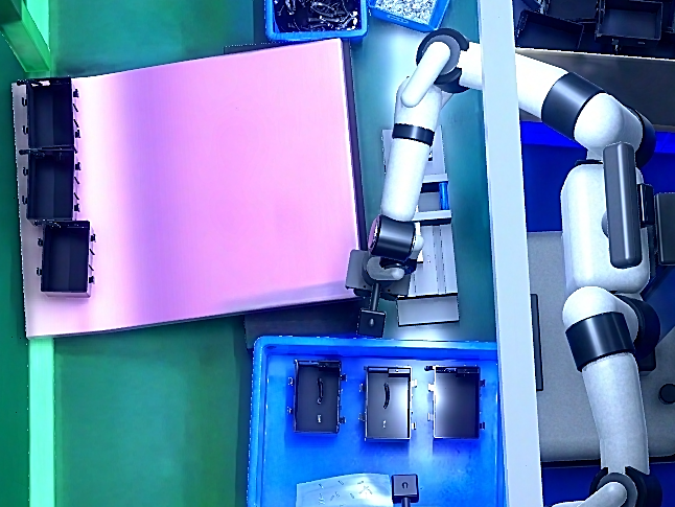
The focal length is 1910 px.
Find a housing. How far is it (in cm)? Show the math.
Location: (61, 96)
Edges: (47, 77), (52, 148)
Size in pixels = √((52 − 47)² + (148 − 77)²) = 71 px
Physical size ≈ 12.7 cm
Depth = focal length × physical size ÷ size in pixels = 1910 × 12.7 ÷ 71 = 341.6 cm
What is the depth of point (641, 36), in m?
3.780
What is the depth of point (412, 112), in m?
2.895
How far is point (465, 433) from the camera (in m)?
3.262
